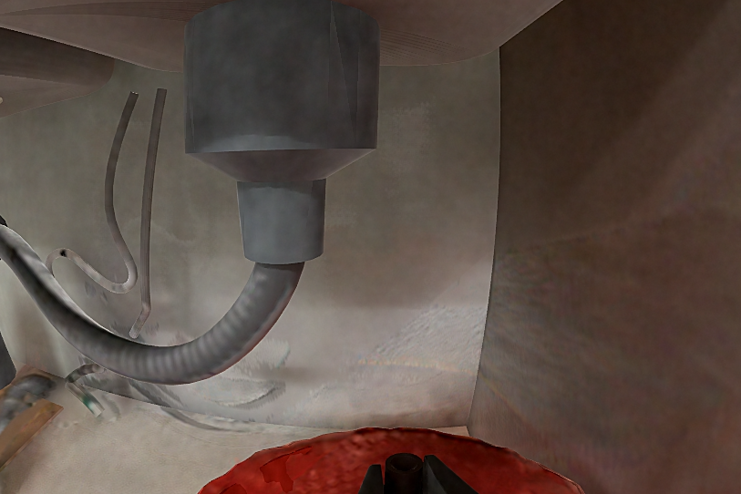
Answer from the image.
Relative to the TCP, is the supply hoses at 132,100 off to the right?
no
With 20 centimeters more along my pointing direction, would I still be short of the supply hoses at 132,100?
yes
